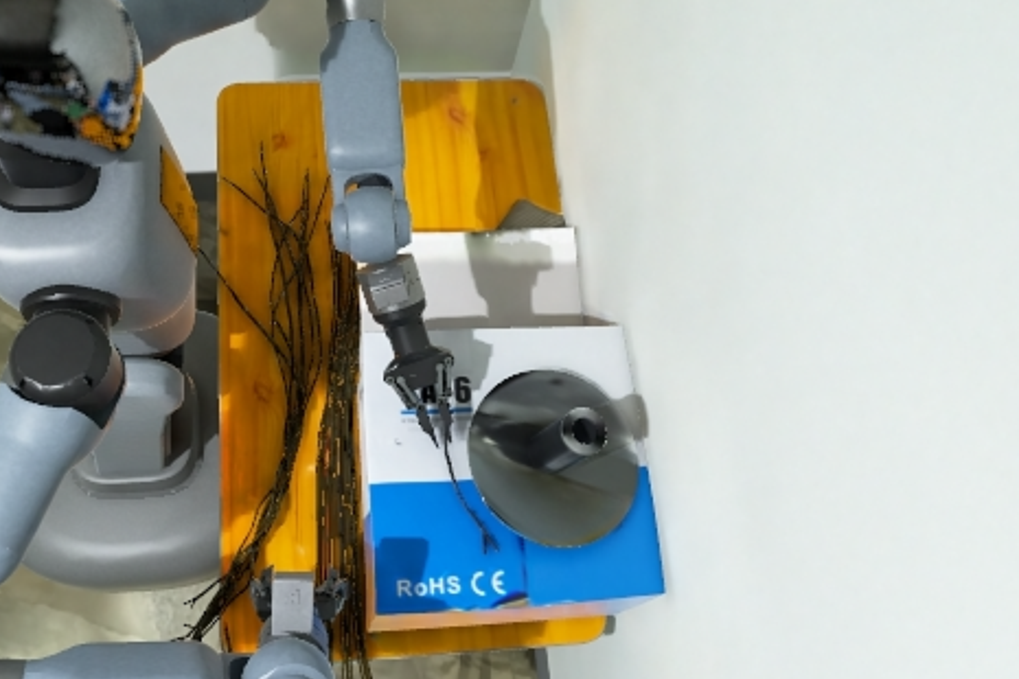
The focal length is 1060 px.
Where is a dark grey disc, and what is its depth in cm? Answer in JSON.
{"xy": [555, 432], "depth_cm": 128.3}
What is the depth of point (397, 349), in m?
1.325
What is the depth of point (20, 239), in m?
1.064
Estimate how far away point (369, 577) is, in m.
1.530
